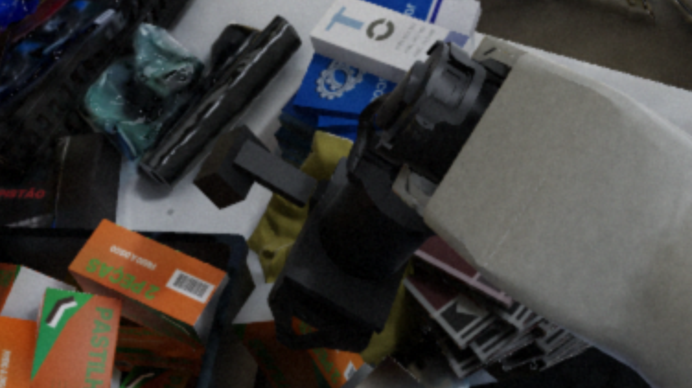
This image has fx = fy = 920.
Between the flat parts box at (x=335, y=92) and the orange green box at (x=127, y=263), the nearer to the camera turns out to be the orange green box.
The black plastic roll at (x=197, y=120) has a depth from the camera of 85 centimeters.
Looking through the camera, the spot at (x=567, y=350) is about 66 centimeters away.
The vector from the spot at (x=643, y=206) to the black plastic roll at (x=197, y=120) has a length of 58 centimeters.
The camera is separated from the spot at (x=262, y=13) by 95 centimeters.
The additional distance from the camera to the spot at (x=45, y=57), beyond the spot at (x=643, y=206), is 50 centimeters.
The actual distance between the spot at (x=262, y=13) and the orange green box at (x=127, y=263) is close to 39 centimeters.
